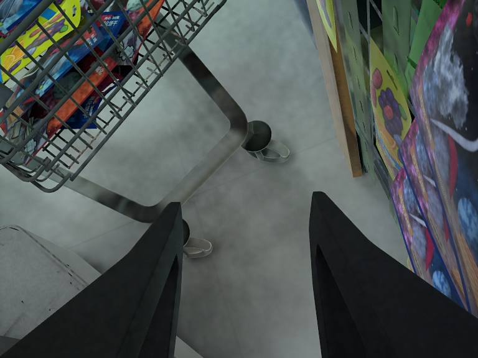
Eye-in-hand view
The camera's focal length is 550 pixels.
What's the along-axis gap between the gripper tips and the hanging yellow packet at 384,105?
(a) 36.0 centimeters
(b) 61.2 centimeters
a
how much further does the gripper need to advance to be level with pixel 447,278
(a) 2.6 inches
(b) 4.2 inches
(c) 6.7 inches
b
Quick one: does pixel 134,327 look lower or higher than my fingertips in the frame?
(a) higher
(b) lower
b
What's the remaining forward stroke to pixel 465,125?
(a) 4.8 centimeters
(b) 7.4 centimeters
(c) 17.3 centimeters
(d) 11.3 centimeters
b
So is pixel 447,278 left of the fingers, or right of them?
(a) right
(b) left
a
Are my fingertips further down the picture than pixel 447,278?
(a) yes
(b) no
b
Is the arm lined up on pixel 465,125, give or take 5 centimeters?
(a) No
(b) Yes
a
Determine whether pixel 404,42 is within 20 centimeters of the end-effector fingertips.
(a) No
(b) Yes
a
